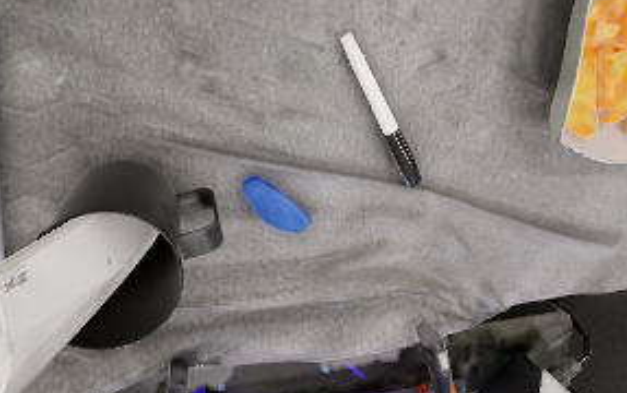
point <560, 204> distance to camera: 45.1 centimetres
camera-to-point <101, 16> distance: 26.2 centimetres
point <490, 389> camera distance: 49.9 centimetres
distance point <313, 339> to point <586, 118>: 28.6 centimetres
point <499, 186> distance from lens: 41.9 centimetres
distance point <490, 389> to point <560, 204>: 20.2 centimetres
